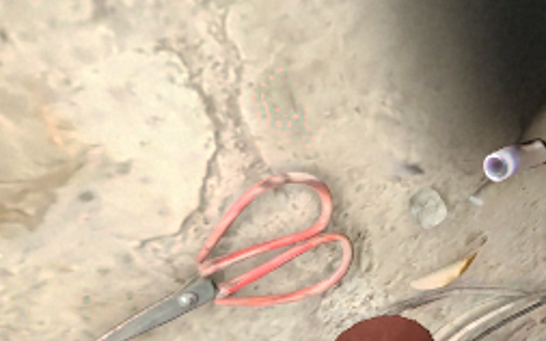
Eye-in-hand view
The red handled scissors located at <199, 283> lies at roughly 0.31 m from the camera.
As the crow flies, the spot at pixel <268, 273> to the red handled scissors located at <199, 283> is 0.05 m.
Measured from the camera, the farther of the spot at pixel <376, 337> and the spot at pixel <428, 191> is the spot at pixel <428, 191>.
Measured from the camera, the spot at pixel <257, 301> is 0.33 m away.
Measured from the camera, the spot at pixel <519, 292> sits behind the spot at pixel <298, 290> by 0.05 m.
